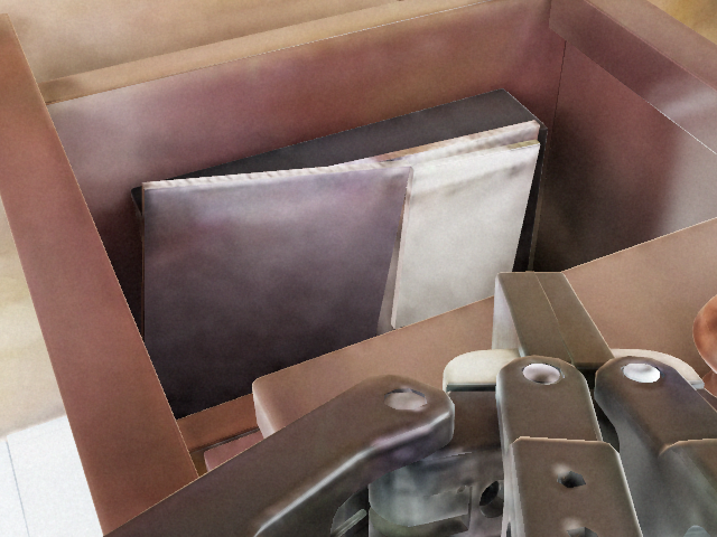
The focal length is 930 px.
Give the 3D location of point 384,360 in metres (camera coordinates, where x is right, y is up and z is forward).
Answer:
(0.006, -0.020, 0.204)

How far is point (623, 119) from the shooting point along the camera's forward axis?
693mm

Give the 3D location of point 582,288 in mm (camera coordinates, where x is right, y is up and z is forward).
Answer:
(53, -5, 220)

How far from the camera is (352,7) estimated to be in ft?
2.554

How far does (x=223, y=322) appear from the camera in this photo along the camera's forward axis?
64.9 cm

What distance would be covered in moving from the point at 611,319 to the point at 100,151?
468 mm

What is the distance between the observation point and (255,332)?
666mm

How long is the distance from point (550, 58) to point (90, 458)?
0.508 m

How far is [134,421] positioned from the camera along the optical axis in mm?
382

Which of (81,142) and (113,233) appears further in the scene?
(113,233)

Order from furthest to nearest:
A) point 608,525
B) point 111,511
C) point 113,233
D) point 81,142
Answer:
point 113,233 > point 81,142 > point 111,511 > point 608,525

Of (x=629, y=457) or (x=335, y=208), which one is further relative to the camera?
(x=335, y=208)

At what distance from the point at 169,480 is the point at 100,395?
56mm

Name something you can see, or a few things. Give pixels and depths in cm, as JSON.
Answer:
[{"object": "magazine", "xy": [528, 134], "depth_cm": 66.9}]

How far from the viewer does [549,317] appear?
0.145 meters

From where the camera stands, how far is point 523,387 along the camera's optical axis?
11.7 cm

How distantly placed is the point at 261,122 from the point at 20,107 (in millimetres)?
163

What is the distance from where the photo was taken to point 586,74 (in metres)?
0.719
